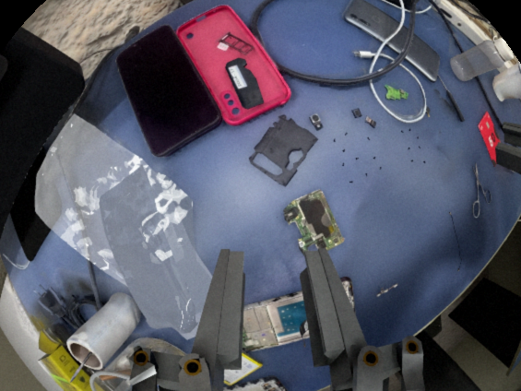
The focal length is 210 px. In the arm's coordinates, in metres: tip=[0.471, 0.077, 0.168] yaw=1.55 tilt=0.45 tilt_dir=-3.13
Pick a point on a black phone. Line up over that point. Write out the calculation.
Black phone: pixel (160, 69)
Going straight down, the gripper lands at: (267, 228)
Offset right in the picture ≈ -0.115 m
Offset up in the picture ≈ 0.177 m
Picture right, in the arm's axes = (cos(yaw), sin(yaw)) = (cos(1.55), sin(1.55)) = (0.021, 1.000)
Picture up, in the arm's axes = (-sin(yaw), cos(yaw)) = (-1.000, 0.021)
Move = offset right · picture right + offset up · picture up = -0.115 · (0.021, 1.000) + 0.177 · (-1.000, 0.021) = (-0.179, -0.111) m
Target = tip + move = (0.471, 0.077) + (-0.179, -0.111) = (0.292, -0.034) m
Length of the move = √((-0.179)² + (-0.111)²) = 0.211 m
Lined up before moving (within 0.02 m)? 0.211 ≥ 0.02, so no
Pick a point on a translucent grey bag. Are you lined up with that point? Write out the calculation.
Translucent grey bag: pixel (136, 262)
Going straight down, the gripper lands at: (267, 228)
Offset right in the picture ≈ -0.128 m
Offset up in the picture ≈ -0.027 m
Picture right, in the arm's axes = (cos(yaw), sin(yaw)) = (cos(1.55), sin(1.55)) = (0.021, 1.000)
Picture up, in the arm's axes = (-sin(yaw), cos(yaw)) = (-1.000, 0.021)
Move = offset right · picture right + offset up · picture up = -0.128 · (0.021, 1.000) + (-0.027) · (-1.000, 0.021) = (0.024, -0.129) m
Target = tip + move = (0.471, 0.077) + (0.024, -0.129) = (0.495, -0.052) m
Length of the move = √(0.024² + (-0.129)²) = 0.131 m
Lined up (within 0.02 m)? 0.131 ≥ 0.02, so no
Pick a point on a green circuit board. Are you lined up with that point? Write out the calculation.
Green circuit board: pixel (310, 216)
Going straight down, the gripper lands at: (267, 228)
Offset right in the picture ≈ 0.044 m
Offset up in the picture ≈ 0.014 m
Picture right, in the arm's axes = (cos(yaw), sin(yaw)) = (cos(1.55), sin(1.55)) = (0.021, 1.000)
Picture up, in the arm's axes = (-sin(yaw), cos(yaw)) = (-1.000, 0.021)
Move = offset right · picture right + offset up · picture up = 0.044 · (0.021, 1.000) + 0.014 · (-1.000, 0.021) = (-0.013, 0.044) m
Target = tip + move = (0.471, 0.077) + (-0.013, 0.044) = (0.458, 0.121) m
Length of the move = √((-0.013)² + 0.044²) = 0.046 m
Lined up (within 0.02 m)? 0.046 ≥ 0.02, so no
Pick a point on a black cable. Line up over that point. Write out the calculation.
Black cable: pixel (408, 41)
Going straight down, the gripper lands at: (267, 228)
Offset right in the picture ≈ 0.158 m
Offset up in the picture ≈ 0.224 m
Picture right, in the arm's axes = (cos(yaw), sin(yaw)) = (cos(1.55), sin(1.55)) = (0.021, 1.000)
Picture up, in the arm's axes = (-sin(yaw), cos(yaw)) = (-1.000, 0.021)
Move = offset right · picture right + offset up · picture up = 0.158 · (0.021, 1.000) + 0.224 · (-1.000, 0.021) = (-0.221, 0.163) m
Target = tip + move = (0.471, 0.077) + (-0.221, 0.163) = (0.250, 0.240) m
Length of the move = √((-0.221)² + 0.163²) = 0.275 m
Lined up before moving (within 0.02 m)? 0.275 ≥ 0.02, so no
